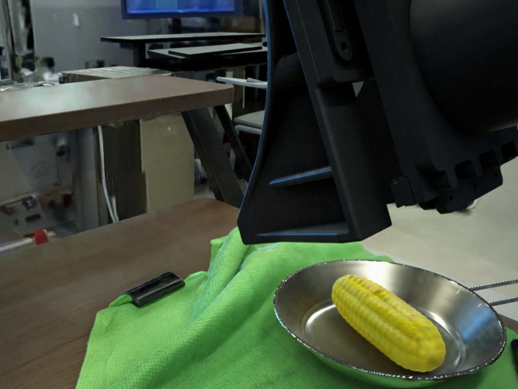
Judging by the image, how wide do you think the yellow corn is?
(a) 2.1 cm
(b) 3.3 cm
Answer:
b
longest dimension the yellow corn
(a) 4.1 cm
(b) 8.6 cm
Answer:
b
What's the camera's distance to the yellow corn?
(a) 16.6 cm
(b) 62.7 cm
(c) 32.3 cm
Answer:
c
